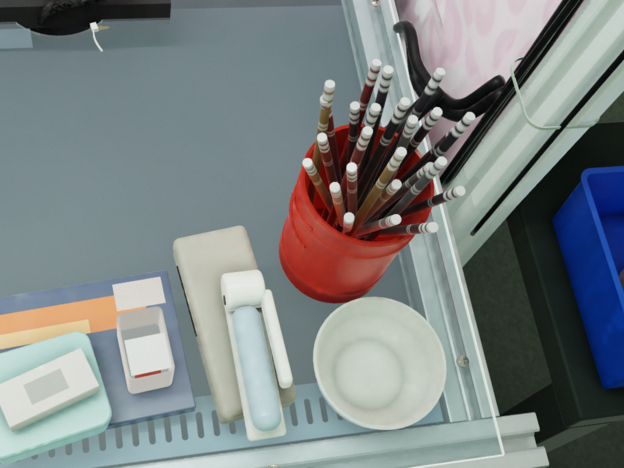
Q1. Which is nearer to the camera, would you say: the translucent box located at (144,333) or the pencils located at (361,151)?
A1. Should be the pencils.

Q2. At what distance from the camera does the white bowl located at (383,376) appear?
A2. Roughly 64.3 centimeters from the viewpoint.

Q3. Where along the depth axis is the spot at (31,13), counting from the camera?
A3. Close to 70.7 centimeters.

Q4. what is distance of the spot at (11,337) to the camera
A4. Looks like 59.4 centimeters.

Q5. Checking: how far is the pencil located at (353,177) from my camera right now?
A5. It's about 50.0 centimeters away.

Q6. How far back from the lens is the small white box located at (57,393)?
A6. Somewhere near 54.7 centimeters.

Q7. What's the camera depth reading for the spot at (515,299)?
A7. The spot at (515,299) sits about 156.2 centimeters away.

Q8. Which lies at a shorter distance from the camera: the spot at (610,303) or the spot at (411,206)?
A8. The spot at (411,206) is closer to the camera.

